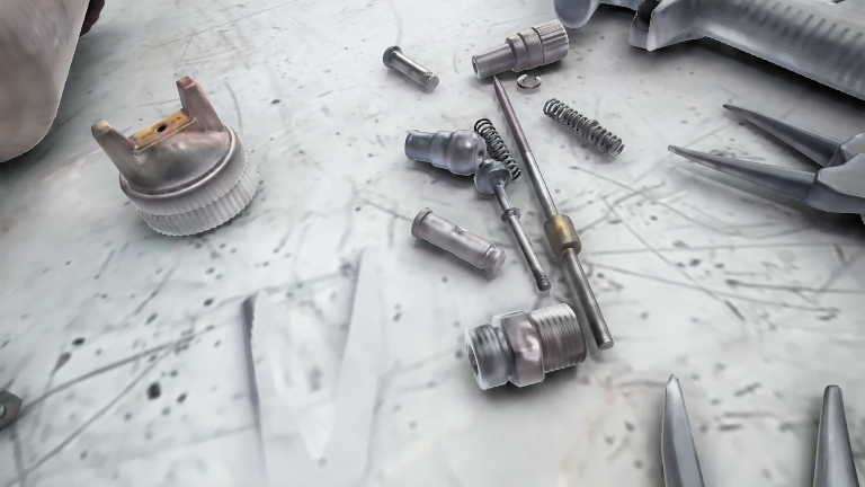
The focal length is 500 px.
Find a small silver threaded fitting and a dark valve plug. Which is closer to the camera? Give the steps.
Small silver threaded fitting: at (534, 354), depth ≈ 9.8 cm
Dark valve plug: at (465, 156), depth ≈ 14.2 cm
Comparison: 9.8 < 14.2
Answer: small silver threaded fitting
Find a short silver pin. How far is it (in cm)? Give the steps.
Pixel: (444, 235)
Edge pixels: (414, 219), (503, 263)
Size in the image = √((503 − 414)² + (263 − 219)²) = 99 px
True size ≈ 2.6 cm
Distance from the camera = focal length × true size ÷ size in the image = 500 × 2.6 ÷ 99 = 13.1 cm
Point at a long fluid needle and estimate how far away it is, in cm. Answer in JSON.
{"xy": [561, 236], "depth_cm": 12.3}
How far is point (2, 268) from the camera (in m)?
0.151
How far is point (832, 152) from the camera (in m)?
0.131
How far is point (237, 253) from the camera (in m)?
0.143
